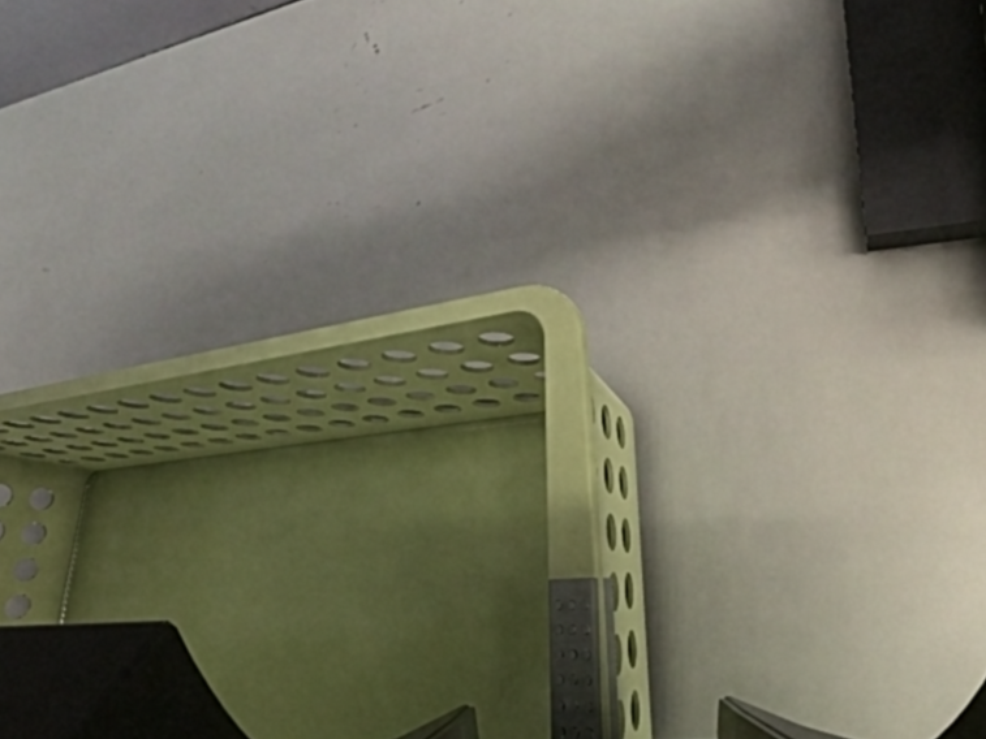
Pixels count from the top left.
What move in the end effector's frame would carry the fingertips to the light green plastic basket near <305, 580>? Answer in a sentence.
Shift 0.104 metres left, 0.051 metres down and 0.100 metres forward.
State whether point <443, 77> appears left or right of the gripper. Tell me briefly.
My answer: left.
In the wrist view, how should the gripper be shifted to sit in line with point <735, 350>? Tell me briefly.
0.048 metres right and 0.042 metres up, roughly.
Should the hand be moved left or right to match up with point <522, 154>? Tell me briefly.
Looks like left.
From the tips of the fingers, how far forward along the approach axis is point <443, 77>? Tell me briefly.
Around 0.233 metres forward.
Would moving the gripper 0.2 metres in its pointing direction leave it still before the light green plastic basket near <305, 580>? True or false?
False
